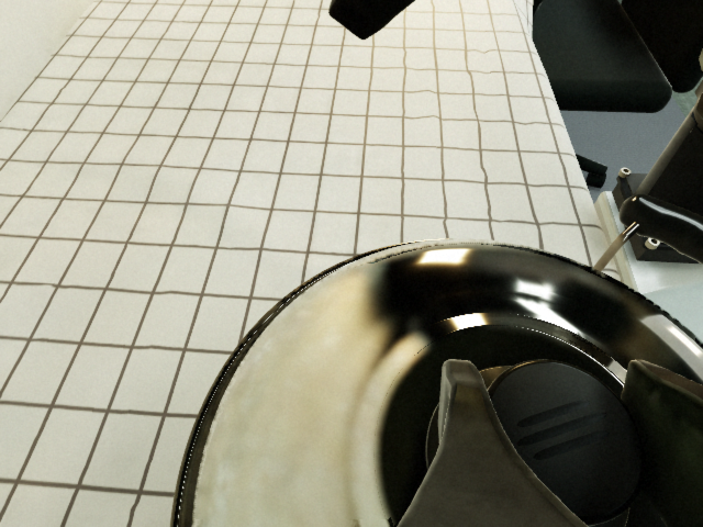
- estimated depth of point (603, 183): 56.9 inches
- farthest of point (193, 19) and point (410, 343): Point (193, 19)
- point (347, 356) depth estimate: 6.0 inches
- depth of point (24, 322): 13.7 inches
- point (478, 517) camera depth: 2.0 inches
- point (65, 178) depth from viewpoint: 17.3 inches
- 3D distance between point (410, 343) and point (478, 517): 3.9 inches
